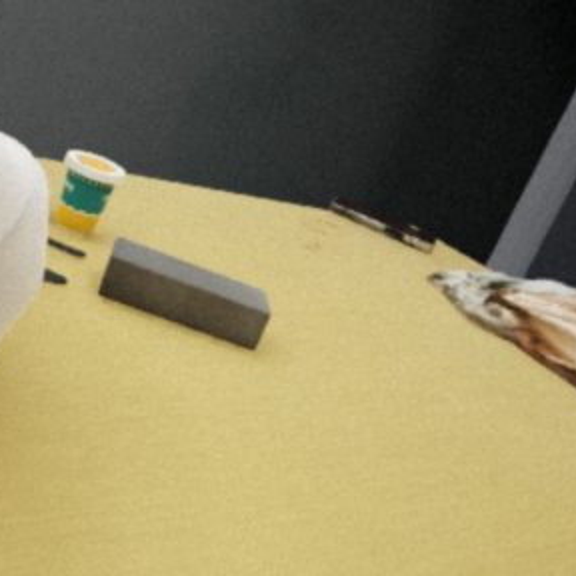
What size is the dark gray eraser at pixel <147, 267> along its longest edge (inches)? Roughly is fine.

roughly 5in

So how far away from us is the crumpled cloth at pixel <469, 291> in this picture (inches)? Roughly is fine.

roughly 42in

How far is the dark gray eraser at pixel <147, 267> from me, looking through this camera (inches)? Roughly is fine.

roughly 25in

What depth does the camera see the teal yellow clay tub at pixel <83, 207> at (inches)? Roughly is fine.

roughly 29in

